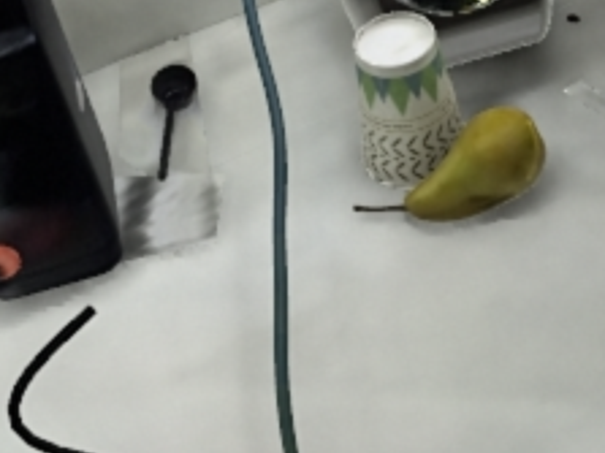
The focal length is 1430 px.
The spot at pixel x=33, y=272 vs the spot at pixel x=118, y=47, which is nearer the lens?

spot at pixel x=33, y=272

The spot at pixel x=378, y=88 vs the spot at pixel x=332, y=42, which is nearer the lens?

spot at pixel x=378, y=88

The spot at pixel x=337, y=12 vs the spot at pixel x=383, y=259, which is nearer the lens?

spot at pixel x=383, y=259

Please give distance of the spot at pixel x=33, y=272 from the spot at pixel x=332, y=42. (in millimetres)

334

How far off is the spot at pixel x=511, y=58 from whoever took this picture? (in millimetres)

1163

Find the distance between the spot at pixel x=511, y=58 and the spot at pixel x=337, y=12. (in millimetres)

170

